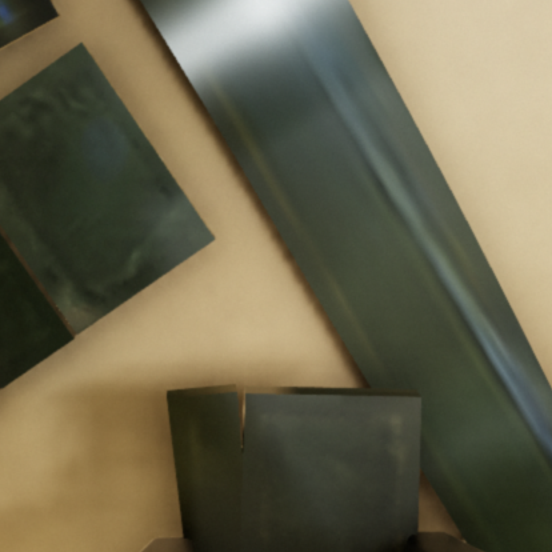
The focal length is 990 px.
[request] Depth estimate for the spot at pixel x=202, y=536, please. I need it in cm.
[reply] From the viewpoint of this photo, the spot at pixel x=202, y=536 is 10.1 centimeters away.
[request] depth from camera for the dark square tile near x=83, y=252
I need it in cm.
[reply] Looking through the camera, the dark square tile near x=83, y=252 is about 11.9 centimeters away.
[request] What's the depth of the spot at pixel x=68, y=454 in this frame? I need it in cm.
[reply] The range from the camera to the spot at pixel x=68, y=454 is 12.7 centimeters.
[request] How far does the camera sit from the spot at pixel x=400, y=124? I need it in cm.
[reply] The camera is separated from the spot at pixel x=400, y=124 by 11.9 centimeters.
[request] Which is the closer of the two, the spot at pixel x=419, y=424 or the spot at pixel x=472, y=399?
[reply] Of the two, the spot at pixel x=419, y=424 and the spot at pixel x=472, y=399, the one nearest the camera is the spot at pixel x=419, y=424.
[request] depth from camera for the spot at pixel x=119, y=206
I need it in cm.
[reply] The spot at pixel x=119, y=206 appears at a camera distance of 11.8 centimeters.
